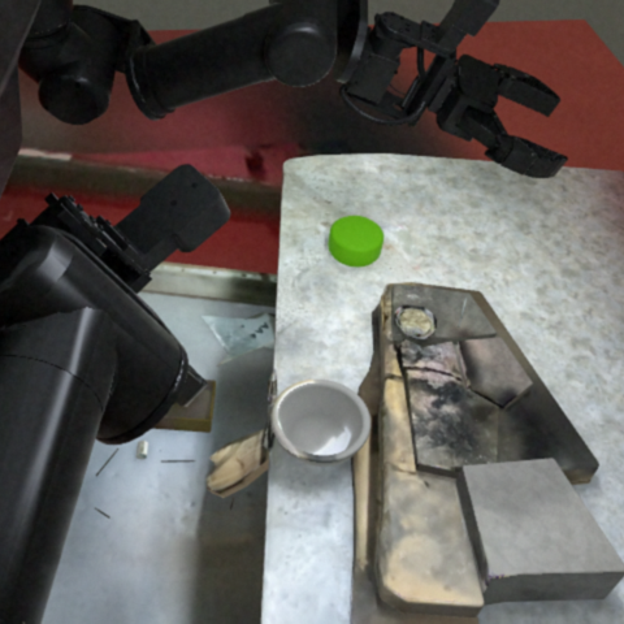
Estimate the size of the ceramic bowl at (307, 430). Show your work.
True size ≈ 8.8 cm
Edges: (272, 423), (370, 423)
Size in the image = 370 − 272 = 98 px
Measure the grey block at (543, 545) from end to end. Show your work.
True size ≈ 11.6 cm
Edges: (535, 459), (548, 600)
Size in the image = √((548 − 535)² + (600 − 459)²) = 142 px
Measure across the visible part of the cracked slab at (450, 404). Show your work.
True size ≈ 7.6 cm
Edges: (408, 412), (486, 399)
Size in the image = √((486 − 408)² + (412 − 399)²) = 79 px
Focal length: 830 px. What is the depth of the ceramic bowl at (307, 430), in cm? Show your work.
Distance from the camera = focal length × true size / size in the image = 830 × 8.8 / 98 = 74.5 cm
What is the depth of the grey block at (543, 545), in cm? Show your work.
Distance from the camera = focal length × true size / size in the image = 830 × 11.6 / 142 = 67.8 cm
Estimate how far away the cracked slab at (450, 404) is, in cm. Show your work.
Distance from the camera = focal length × true size / size in the image = 830 × 7.6 / 79 = 79.8 cm
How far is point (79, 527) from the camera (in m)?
0.94
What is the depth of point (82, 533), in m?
0.94
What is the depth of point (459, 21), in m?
0.85
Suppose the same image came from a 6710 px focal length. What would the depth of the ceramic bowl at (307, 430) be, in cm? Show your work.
Distance from the camera = focal length × true size / size in the image = 6710 × 8.8 / 98 = 602.5 cm
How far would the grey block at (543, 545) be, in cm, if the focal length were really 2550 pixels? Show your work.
Distance from the camera = focal length × true size / size in the image = 2550 × 11.6 / 142 = 208.3 cm
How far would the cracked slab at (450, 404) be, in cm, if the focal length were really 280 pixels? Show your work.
Distance from the camera = focal length × true size / size in the image = 280 × 7.6 / 79 = 26.9 cm
